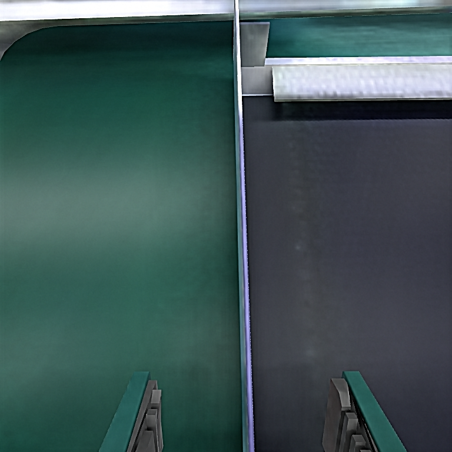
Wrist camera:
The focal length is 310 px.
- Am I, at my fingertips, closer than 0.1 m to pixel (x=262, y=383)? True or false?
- true
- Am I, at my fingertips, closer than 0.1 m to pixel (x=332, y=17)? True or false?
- false
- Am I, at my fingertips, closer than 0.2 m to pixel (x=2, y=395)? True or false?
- true
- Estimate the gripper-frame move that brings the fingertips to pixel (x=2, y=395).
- left by 0.110 m; down by 0.050 m; forward by 0.051 m
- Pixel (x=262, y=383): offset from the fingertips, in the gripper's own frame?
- right by 0.010 m; down by 0.032 m; forward by 0.040 m
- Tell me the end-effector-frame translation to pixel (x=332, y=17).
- right by 0.076 m; up by 0.143 m; forward by 0.214 m
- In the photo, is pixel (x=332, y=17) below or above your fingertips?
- above
